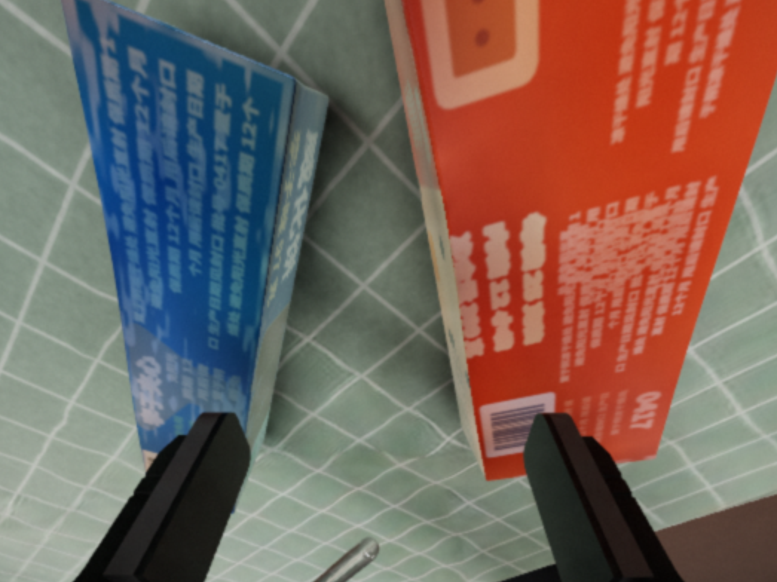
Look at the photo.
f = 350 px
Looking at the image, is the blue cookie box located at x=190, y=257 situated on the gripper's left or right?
left
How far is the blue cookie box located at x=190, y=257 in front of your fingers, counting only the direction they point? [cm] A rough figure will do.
roughly 4 cm
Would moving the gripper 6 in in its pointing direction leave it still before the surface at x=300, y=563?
no
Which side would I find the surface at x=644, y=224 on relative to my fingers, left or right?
right
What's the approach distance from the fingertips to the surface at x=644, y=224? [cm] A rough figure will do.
roughly 4 cm
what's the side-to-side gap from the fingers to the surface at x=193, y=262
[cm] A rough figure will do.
left by 6 cm
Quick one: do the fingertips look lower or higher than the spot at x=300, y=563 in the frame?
higher
